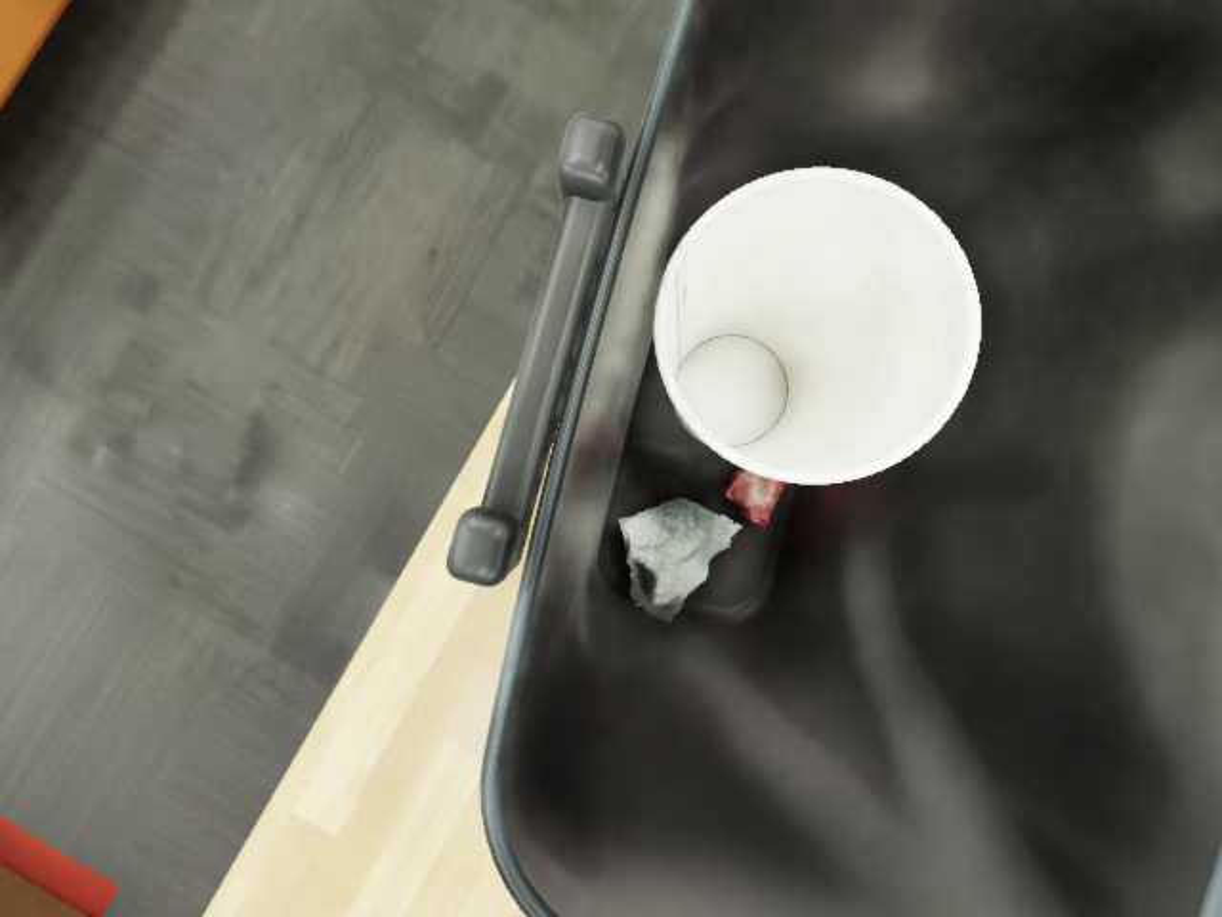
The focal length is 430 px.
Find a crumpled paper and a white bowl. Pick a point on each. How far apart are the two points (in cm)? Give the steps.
Crumpled paper: pixel (682, 551), depth ≈ 20.4 cm
White bowl: pixel (842, 279), depth ≈ 15.4 cm
Gap in the image plane ≈ 11.9 cm
Depth gap = 20.4 - 15.4 = 5.0 cm
Distance = sqrt(gap in the image plane^2 + depth gap^2) = sqrt(11.9^2 + 5.0^2) = 12.9 cm
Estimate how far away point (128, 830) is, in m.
0.945
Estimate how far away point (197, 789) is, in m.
0.947
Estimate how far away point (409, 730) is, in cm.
23.6
